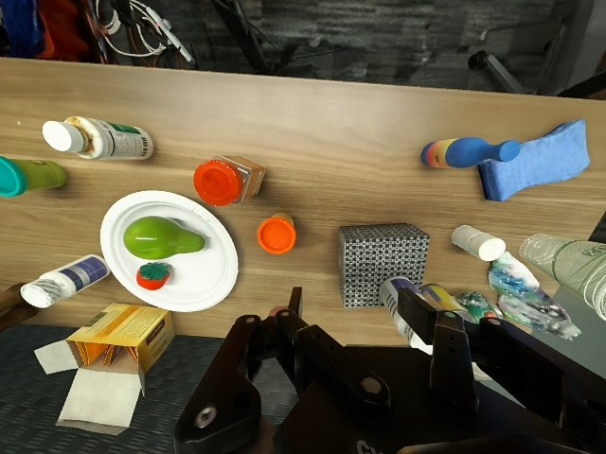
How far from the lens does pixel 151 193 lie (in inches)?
10.71

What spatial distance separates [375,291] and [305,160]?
0.699 feet

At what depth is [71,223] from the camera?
0.315 m

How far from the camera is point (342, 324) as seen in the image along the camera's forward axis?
372mm

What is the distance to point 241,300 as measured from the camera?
358 mm

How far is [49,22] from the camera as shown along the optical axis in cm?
81.1

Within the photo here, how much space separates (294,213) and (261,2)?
1397 millimetres

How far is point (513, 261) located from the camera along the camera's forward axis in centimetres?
29.5

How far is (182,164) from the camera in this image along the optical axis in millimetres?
279

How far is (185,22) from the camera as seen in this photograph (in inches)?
41.52

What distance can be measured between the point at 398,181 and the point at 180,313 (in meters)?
0.456

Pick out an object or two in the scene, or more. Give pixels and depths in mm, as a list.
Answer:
- yellow open carton (96,390): 309 mm
- blue toy bottle (447,154): 215 mm
- green container (47,177): 266 mm
- clear plastic cups (585,274): 225 mm
- white bottle (130,137): 233 mm

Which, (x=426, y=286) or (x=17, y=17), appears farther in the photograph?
(x=17, y=17)

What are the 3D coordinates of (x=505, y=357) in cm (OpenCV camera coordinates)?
(10.1, 6.5, 9.5)

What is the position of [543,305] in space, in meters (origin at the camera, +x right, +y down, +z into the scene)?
(0.376, 0.123, 0.298)

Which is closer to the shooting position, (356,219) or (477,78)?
(356,219)

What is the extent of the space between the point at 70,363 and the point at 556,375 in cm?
55.3

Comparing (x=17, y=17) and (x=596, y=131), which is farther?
(x=17, y=17)
